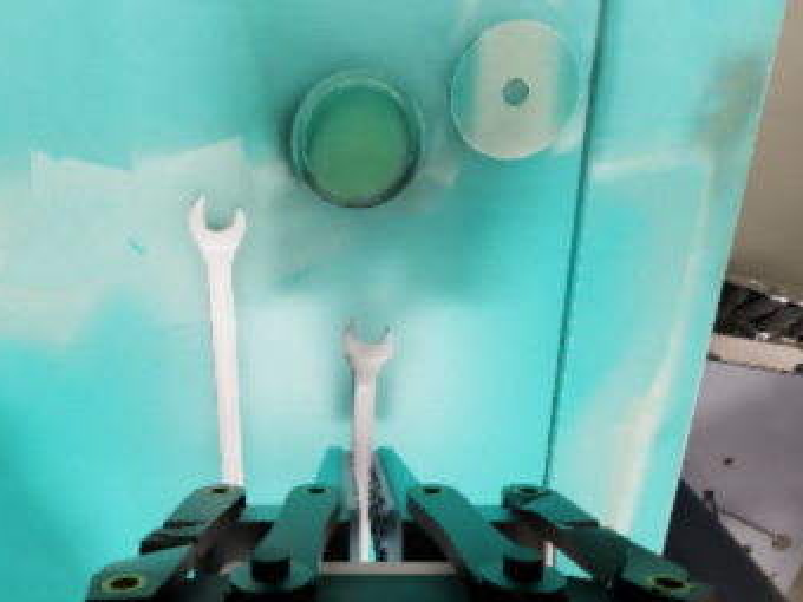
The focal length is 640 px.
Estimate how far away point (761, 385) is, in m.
0.870
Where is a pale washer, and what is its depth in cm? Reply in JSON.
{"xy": [530, 128], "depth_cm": 19.1}
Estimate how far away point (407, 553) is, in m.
0.129
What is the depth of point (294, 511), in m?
0.120
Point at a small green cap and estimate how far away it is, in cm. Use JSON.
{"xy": [353, 121], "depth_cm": 17.7}
